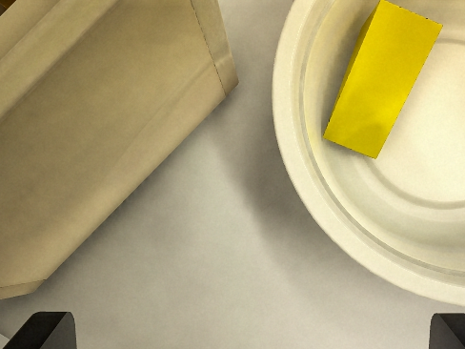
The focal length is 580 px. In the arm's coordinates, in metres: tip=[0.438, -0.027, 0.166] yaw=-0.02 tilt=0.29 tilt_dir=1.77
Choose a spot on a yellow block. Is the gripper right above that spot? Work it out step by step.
Yellow block: at (384, 76)
Where the gripper would land: (266, 283)
Error right in the image ≈ 0.051 m
Error up in the image ≈ 0.090 m
Image right, in the arm's axes = (cos(yaw), sin(yaw)) = (cos(-0.02), sin(-0.02)) = (1.000, -0.020)
Image up, in the arm's axes = (-sin(yaw), cos(yaw)) = (0.020, 1.000)
Move = error right × image right + error up × image up = 0.051 × (1.000, -0.020) + 0.090 × (0.020, 1.000) = (0.053, 0.089) m
Goal = tip + move = (0.438, -0.027) + (0.053, 0.089) = (0.491, 0.062) m
Distance to move = √(0.053² + 0.089²) = 0.104 m
Lined up (within 0.02 m)? 0.104 ≥ 0.02, so no
